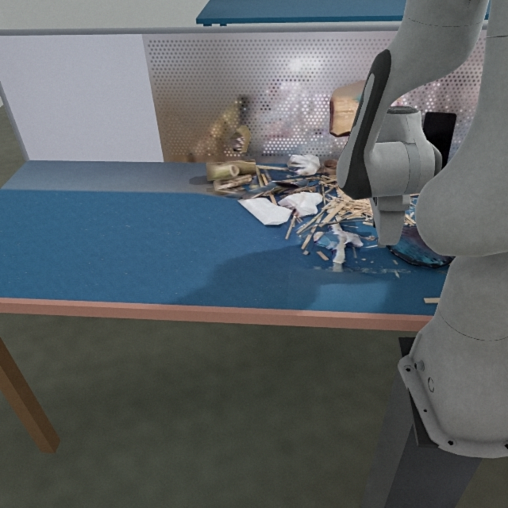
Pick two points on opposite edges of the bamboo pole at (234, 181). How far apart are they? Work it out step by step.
True size ≈ 10.3 cm
Opposite edges: (214, 185), (251, 178)
Apparent size = √((251 - 214)² + (185 - 178)²) = 38 px
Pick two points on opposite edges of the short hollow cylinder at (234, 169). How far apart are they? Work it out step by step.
True size ≈ 13.6 cm
Opposite edges: (206, 171), (256, 168)
Apparent size = √((256 - 206)² + (171 - 168)²) = 50 px
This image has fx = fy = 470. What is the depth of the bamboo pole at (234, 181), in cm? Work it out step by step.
Depth = focal length · true size / apparent size = 470 · 10.3 / 38 = 127.4 cm
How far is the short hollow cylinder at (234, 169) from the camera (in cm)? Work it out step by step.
Depth = focal length · true size / apparent size = 470 · 13.6 / 50 = 127.8 cm
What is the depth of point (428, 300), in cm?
91.4
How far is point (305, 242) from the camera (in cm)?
107.0
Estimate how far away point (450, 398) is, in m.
0.672
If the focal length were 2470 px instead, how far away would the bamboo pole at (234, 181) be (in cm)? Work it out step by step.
Depth = focal length · true size / apparent size = 2470 · 10.3 / 38 = 669.5 cm
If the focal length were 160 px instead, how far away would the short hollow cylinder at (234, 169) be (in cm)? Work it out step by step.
Depth = focal length · true size / apparent size = 160 · 13.6 / 50 = 43.5 cm
